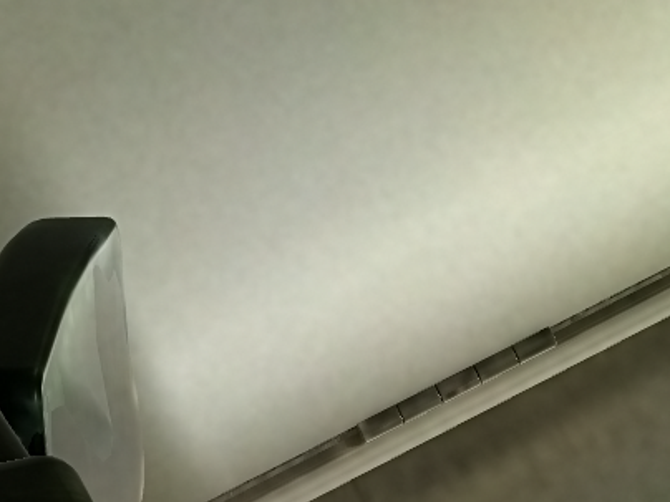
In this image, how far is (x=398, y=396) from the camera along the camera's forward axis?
39.04 inches

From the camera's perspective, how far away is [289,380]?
0.85m

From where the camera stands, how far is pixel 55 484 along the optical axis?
3.86 inches

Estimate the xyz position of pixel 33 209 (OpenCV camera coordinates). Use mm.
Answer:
(-74, -10, 545)

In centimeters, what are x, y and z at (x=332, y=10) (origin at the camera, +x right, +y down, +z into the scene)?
(-0.1, -5.7, 51.9)

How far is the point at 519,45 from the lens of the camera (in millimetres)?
612

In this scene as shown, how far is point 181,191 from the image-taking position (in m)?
0.59

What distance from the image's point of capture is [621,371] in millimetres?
1129

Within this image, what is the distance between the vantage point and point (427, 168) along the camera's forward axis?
679mm

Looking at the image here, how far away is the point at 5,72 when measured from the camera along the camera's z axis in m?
0.46

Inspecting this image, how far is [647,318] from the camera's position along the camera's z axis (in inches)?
41.48

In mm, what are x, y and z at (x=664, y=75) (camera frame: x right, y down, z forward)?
(108, -58, 715)
